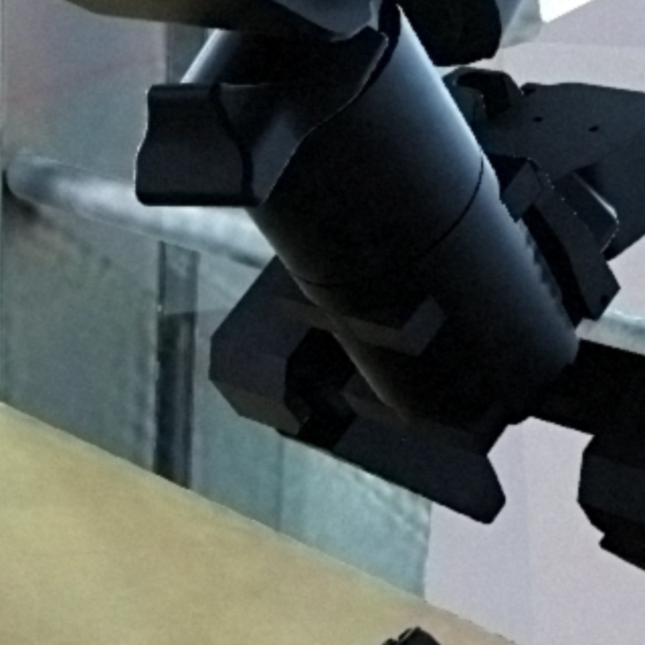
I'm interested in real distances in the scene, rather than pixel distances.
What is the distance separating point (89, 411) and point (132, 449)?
2.43 inches

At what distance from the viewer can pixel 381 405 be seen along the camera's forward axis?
507mm

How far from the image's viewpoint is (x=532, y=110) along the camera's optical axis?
0.537 meters

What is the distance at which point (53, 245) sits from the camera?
1661mm

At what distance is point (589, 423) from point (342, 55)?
0.126 m

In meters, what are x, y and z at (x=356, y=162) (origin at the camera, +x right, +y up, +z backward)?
(0.008, 0.036, -0.437)

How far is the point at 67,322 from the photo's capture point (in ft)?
5.527

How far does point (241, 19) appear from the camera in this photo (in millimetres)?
396

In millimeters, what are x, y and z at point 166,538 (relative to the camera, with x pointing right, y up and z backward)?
(-99, -137, -1213)

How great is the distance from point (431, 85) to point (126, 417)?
1.316 meters

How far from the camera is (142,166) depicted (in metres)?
0.434

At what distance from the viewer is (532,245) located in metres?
0.491

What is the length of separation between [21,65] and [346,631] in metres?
0.711

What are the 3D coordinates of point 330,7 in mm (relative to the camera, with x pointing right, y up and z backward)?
(2, 64, -397)

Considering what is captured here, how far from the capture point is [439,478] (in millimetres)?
586

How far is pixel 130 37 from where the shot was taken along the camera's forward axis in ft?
5.469
